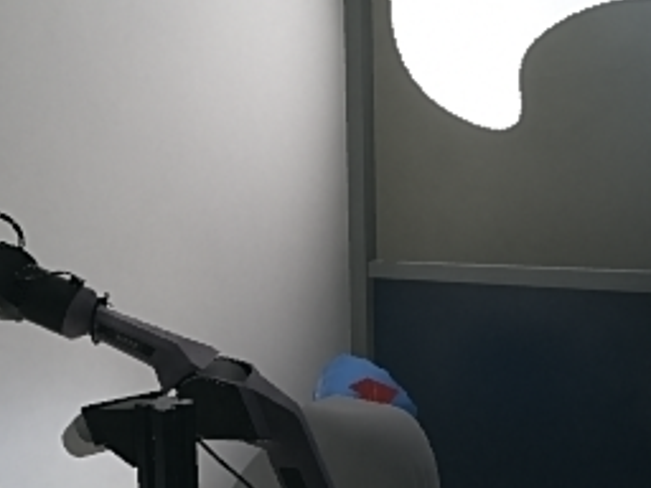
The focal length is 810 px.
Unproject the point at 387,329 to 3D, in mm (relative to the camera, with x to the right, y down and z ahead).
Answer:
(154, 218, 2088)

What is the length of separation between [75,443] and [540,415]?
58.90 inches

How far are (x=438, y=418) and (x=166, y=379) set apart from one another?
1354mm

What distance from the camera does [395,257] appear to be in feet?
6.84

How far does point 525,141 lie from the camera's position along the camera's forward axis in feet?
6.12

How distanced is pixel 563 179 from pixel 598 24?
0.32 metres

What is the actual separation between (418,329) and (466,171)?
40.1cm

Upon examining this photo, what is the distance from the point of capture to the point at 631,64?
1.73 meters

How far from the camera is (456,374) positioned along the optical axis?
1.98 metres

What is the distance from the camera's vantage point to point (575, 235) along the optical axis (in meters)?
1.81

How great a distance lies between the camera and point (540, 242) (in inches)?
73.26

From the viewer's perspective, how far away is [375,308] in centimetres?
210.7

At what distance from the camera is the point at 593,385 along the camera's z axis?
1.79 m

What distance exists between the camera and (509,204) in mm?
1897

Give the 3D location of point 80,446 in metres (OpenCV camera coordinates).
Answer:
(-0.169, 0.140, 0.537)

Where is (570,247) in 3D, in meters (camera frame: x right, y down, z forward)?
(0.520, 0.010, 1.822)
